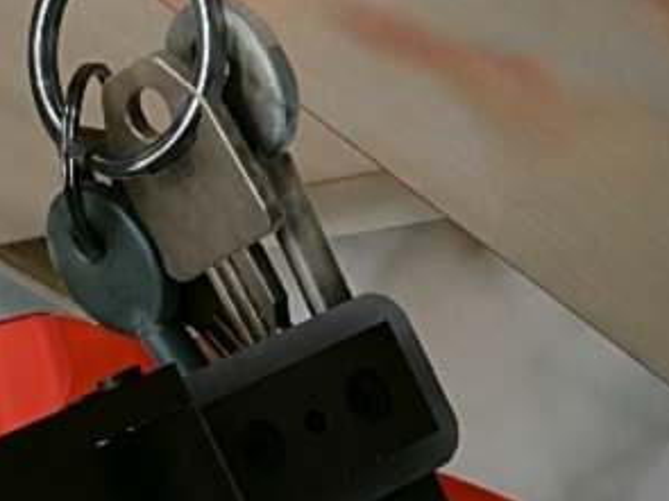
depth from camera for the surface at (316,196)
[m] Leave out the unit. -> 2.09
Could you estimate how far the keys at (198,182) is from the camera, in m? Leave out the unit. -> 0.42
Depth comparison between the surface at (180,125) and the surface at (518,495): which is farther? -> surface at (518,495)
Tell me the distance from the viewpoint to the surface at (595,411). [m] Leave out the unit. -> 1.86
What's the camera's distance to the surface at (339,234), in m? Leave out the unit. -> 2.13
Distance of the surface at (382,286) from camera < 0.8m? Yes or no? -> no
Find the depth of the surface at (178,53). [m] Leave out the unit. -> 0.43
